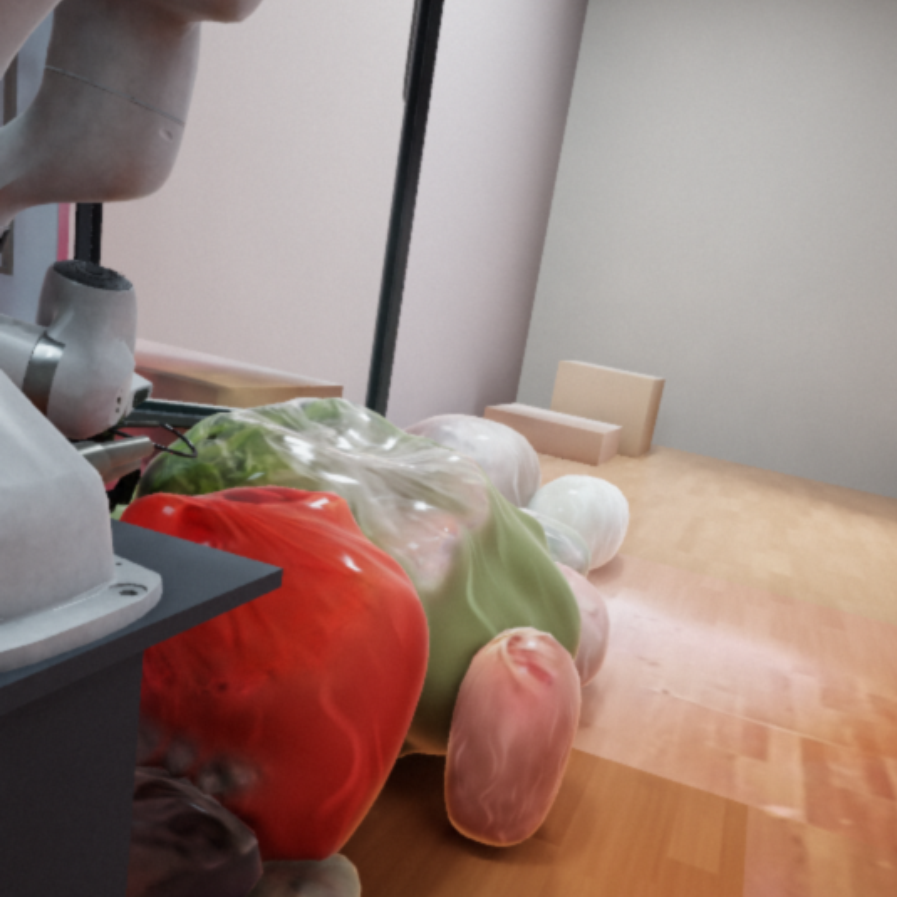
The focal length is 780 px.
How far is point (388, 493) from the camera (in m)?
0.993
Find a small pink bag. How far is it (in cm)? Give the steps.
Position in the image: (525, 693)
Edges: (484, 843), (537, 630)
Apparent size = sqrt((537 - 484)^2 + (843 - 630)^2) = 219 px
True size ≈ 25.1 cm
Depth = focal length * true size / apparent size = 780 * 25.1 / 219 = 89.4 cm
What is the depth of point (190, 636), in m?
0.672
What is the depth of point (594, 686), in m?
1.424
